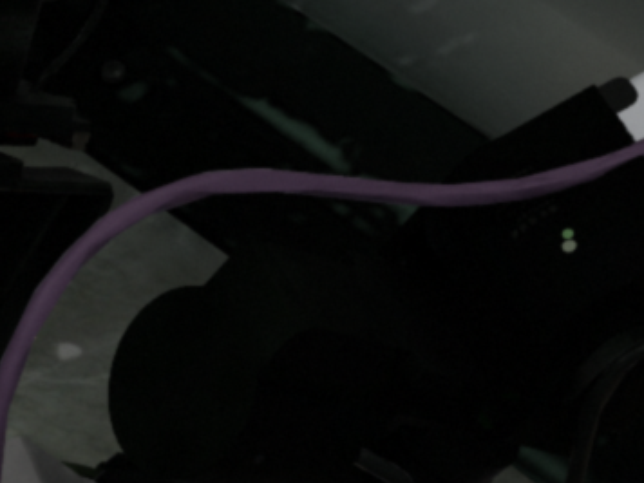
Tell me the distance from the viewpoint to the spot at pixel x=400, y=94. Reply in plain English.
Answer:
That's 1.86 m.
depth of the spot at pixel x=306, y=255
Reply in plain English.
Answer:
Approximately 1.26 m.
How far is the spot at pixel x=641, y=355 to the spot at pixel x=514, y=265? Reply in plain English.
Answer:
It's about 0.05 m.
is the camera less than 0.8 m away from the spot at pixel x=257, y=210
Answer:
no
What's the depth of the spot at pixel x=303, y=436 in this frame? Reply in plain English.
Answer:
Roughly 1.25 m.
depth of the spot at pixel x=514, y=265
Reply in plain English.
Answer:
I'd estimate 1.27 m.
